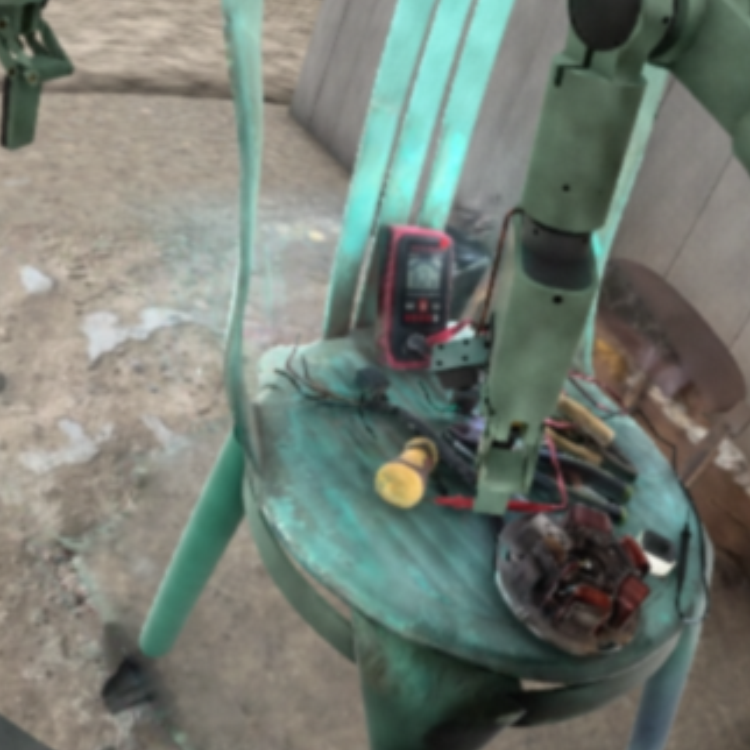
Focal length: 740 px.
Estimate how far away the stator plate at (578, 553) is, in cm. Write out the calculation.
True size ≈ 11.9 cm
Edges: (517, 518), (633, 634)
Apparent size = sqrt((633 - 517)^2 + (634 - 518)^2) = 164 px
Depth = focal length * true size / apparent size = 740 * 11.9 / 164 = 53.7 cm
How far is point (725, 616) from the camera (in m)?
1.228
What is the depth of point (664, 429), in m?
1.360
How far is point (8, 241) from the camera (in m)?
1.327
